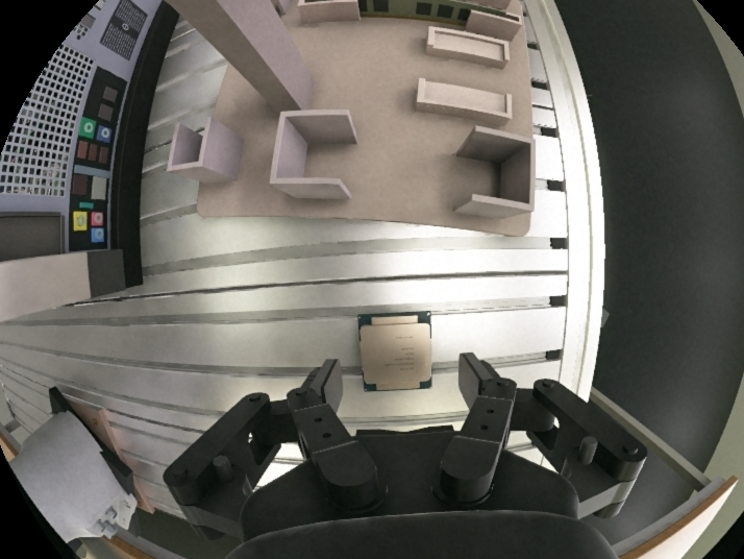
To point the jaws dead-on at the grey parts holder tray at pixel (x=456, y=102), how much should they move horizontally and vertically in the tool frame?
Move 1.3in to the right and 6.1in up to align with the grey parts holder tray at pixel (x=456, y=102).
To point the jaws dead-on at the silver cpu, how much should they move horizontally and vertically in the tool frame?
Move 0.2in to the left and 0.5in up to align with the silver cpu.
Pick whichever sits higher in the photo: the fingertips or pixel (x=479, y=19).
In the photo, pixel (x=479, y=19) appears higher than the fingertips.
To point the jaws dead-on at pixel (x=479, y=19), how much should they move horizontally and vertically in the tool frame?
Move 2.1in to the right and 8.9in up to align with pixel (x=479, y=19).
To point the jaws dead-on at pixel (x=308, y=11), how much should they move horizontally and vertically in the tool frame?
Move 2.4in to the left and 9.3in up to align with pixel (x=308, y=11).
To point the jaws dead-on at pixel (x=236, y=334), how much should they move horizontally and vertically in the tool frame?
Move 4.4in to the left and 0.4in up to align with pixel (x=236, y=334).
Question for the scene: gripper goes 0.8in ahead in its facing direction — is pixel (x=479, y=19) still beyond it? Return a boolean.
false
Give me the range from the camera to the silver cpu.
About 6.9in from the camera.
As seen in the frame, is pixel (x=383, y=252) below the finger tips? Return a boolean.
False.
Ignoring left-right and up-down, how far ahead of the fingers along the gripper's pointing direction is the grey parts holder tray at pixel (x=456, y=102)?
Around 0.6in to go.
